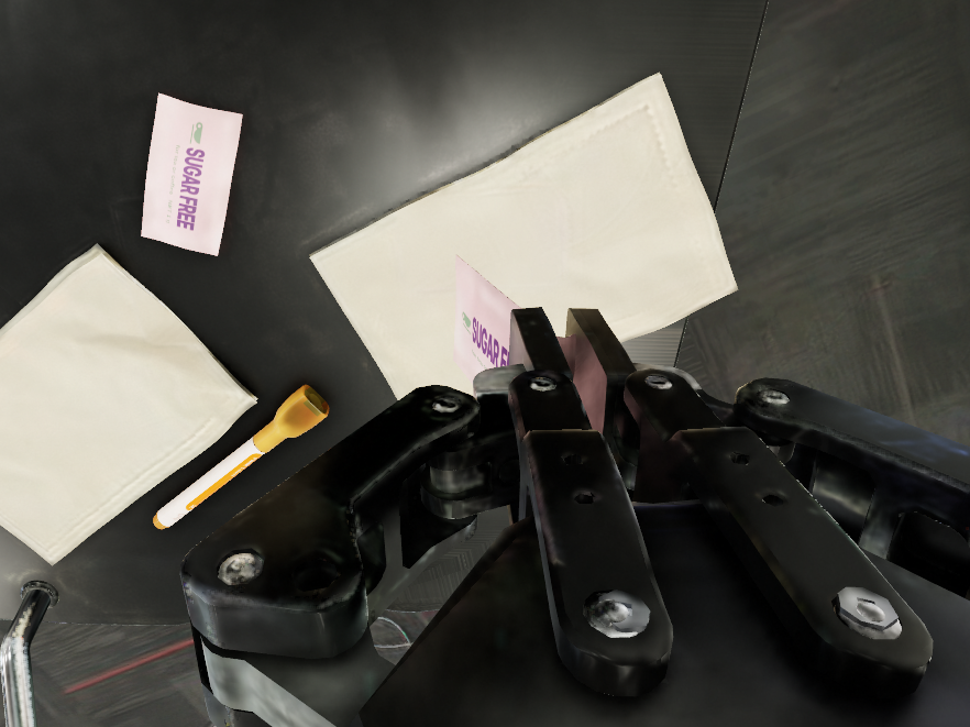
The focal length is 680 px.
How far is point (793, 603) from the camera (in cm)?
7.4
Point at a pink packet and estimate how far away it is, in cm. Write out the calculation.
Location: (209, 154)
Endpoints: (176, 245), (200, 106)
Apparent size = √((200 − 176)² + (245 − 106)²) = 141 px
Physical size ≈ 6.1 cm
Distance = focal length × physical size / apparent size = 680 × 6.1 / 141 = 29.4 cm
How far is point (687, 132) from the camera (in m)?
0.29
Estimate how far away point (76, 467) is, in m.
0.35
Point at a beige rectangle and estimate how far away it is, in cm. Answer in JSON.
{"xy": [72, 431], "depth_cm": 34.5}
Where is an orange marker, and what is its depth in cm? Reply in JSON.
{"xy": [233, 463], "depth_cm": 34.3}
